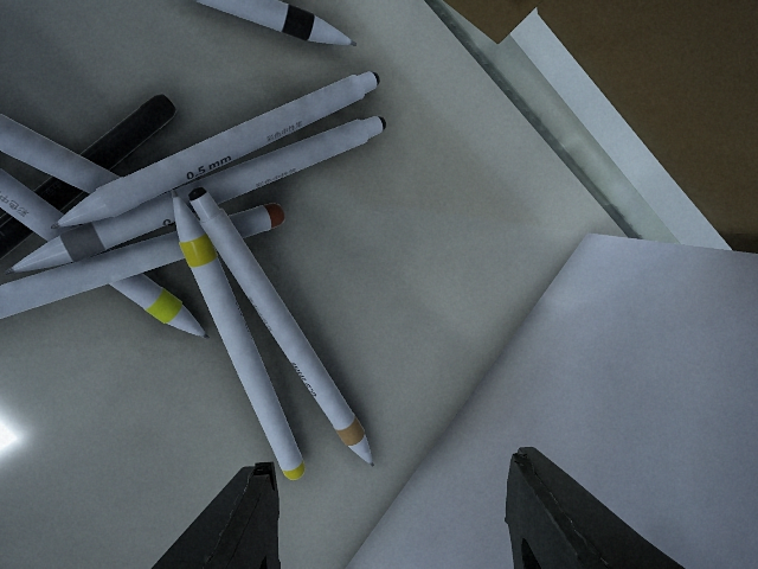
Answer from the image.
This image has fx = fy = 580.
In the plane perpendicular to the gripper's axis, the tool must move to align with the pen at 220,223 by 2.0 in to the left and 0.1 in up.
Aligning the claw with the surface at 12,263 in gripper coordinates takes 5.0 in to the left and 0.5 in down.
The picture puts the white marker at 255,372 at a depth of 8.5 in.
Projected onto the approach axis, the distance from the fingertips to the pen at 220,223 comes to 4.4 in.
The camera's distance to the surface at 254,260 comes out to 8.0 in.
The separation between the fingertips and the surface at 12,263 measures 6.7 in.
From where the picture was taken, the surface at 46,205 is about 7.3 in away.
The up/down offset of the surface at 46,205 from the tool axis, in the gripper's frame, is 0.4 in up.
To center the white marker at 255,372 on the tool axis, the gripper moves 1.8 in to the left and 2.1 in down.
